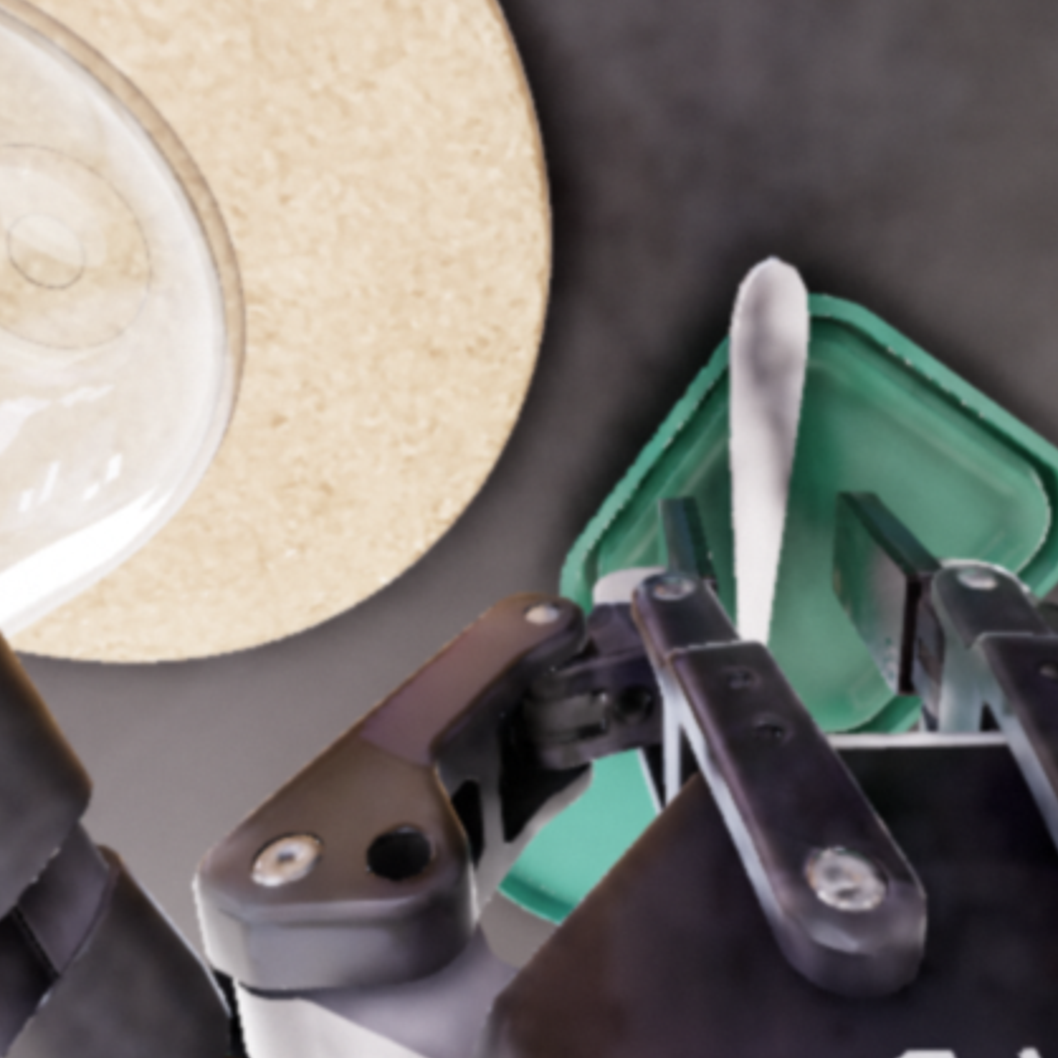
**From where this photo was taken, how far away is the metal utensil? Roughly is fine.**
0.14 m

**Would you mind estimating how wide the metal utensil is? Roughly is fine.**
0.01 m

